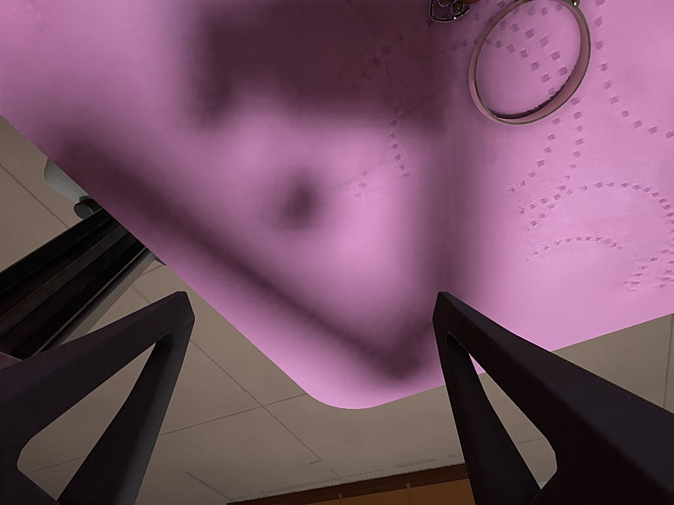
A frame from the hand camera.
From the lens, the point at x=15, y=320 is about 12.8 inches away.
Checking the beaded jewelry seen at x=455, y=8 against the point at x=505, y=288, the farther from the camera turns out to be the point at x=505, y=288.
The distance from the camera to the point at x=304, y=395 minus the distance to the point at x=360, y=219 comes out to 43.9 inches.
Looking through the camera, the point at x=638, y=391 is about 50.6 inches away.
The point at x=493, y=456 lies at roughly 3.3 inches from the camera.
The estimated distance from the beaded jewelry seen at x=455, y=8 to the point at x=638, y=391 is 70.2 inches.
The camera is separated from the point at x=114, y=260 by 17.3 inches.
